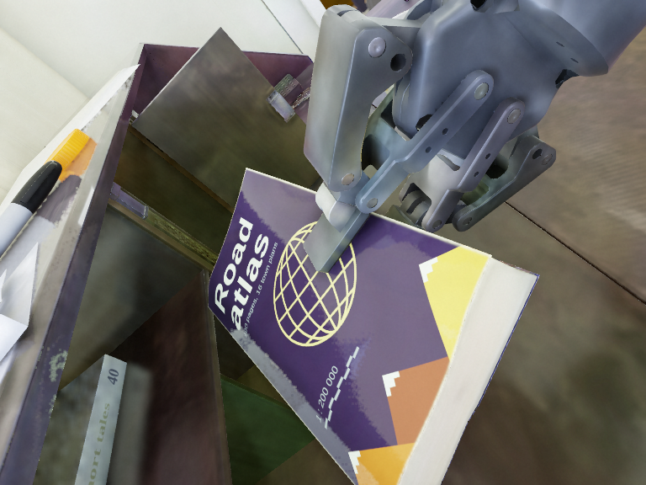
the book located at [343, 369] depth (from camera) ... 0.17 metres.
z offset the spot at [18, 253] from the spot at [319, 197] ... 0.11 metres.
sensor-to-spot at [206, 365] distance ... 0.28 metres.
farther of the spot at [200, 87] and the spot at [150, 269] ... The spot at [200, 87].
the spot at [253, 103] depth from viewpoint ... 0.51 metres.
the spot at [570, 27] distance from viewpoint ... 0.12 metres.
